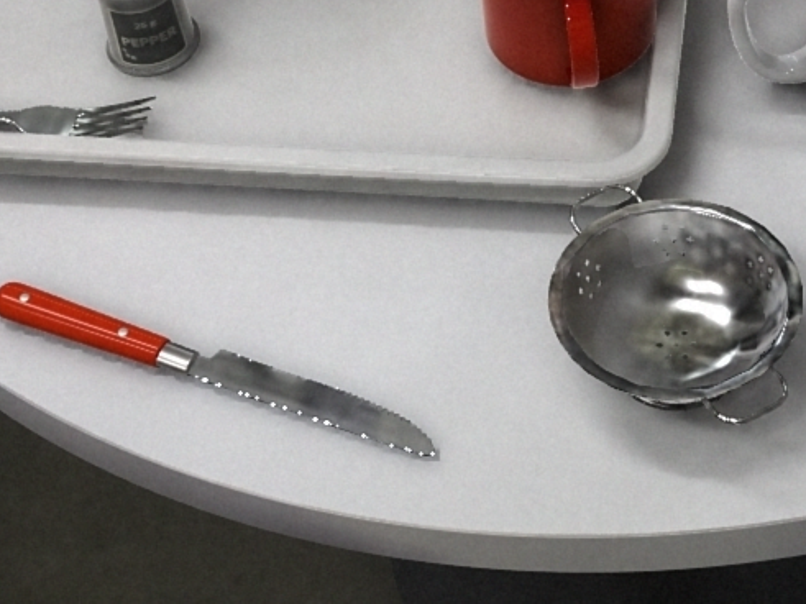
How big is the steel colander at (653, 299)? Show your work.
Physical size ≈ 10.1 cm
Edge pixels: (550, 279), (797, 328)
Size in pixels = √((797 − 550)² + (328 − 279)²) = 252 px
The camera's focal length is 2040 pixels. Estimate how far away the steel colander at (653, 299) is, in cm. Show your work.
Depth = focal length × physical size / size in pixels = 2040 × 10.1 / 252 = 81.8 cm
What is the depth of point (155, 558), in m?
1.634
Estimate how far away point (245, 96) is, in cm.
96.5
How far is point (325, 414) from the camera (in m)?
0.834
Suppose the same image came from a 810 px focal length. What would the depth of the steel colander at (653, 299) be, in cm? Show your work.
Depth = focal length × physical size / size in pixels = 810 × 10.1 / 252 = 32.5 cm
